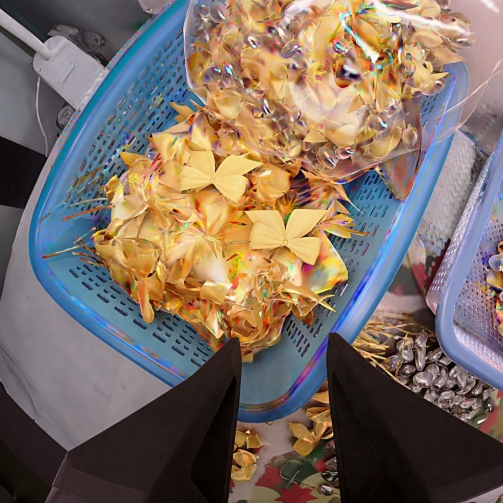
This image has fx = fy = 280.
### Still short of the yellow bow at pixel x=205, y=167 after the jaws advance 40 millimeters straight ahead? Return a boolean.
True

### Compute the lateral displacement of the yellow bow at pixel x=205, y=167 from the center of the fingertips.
It comes to 44 millimeters left.

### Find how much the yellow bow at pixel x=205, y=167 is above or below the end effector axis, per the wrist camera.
Go 58 millimeters up.

